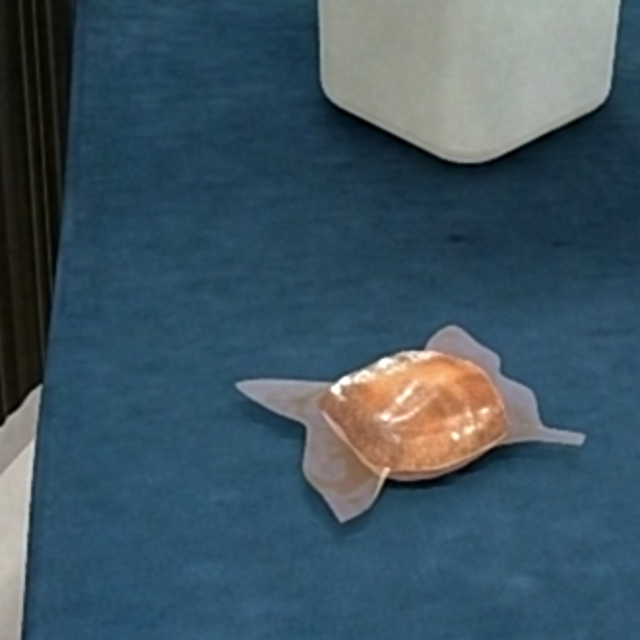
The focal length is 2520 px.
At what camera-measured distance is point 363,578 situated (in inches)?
41.88

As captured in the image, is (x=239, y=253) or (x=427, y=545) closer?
(x=427, y=545)

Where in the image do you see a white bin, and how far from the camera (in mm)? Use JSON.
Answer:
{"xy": [419, 39], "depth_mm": 1322}

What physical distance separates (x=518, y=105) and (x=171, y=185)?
190mm

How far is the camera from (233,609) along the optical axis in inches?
41.24

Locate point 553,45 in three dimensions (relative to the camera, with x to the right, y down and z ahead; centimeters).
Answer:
(12.5, -14.7, 134.1)

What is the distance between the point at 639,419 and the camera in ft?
3.80

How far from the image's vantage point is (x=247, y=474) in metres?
1.13

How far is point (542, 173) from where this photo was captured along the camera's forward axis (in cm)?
134.9

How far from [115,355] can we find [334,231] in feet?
0.51

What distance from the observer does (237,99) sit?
1.42 m

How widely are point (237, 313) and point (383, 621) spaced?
24.2 cm

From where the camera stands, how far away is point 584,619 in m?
1.04

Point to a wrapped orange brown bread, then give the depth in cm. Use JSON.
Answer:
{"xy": [398, 427], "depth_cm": 111.3}

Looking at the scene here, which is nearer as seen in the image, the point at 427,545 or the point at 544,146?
the point at 427,545

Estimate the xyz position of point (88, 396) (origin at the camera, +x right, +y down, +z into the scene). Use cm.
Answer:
(-10.8, 3.5, 117.6)

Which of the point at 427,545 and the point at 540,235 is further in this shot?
the point at 540,235

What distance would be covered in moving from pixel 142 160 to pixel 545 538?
15.06 inches

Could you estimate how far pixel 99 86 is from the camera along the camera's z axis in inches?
56.41
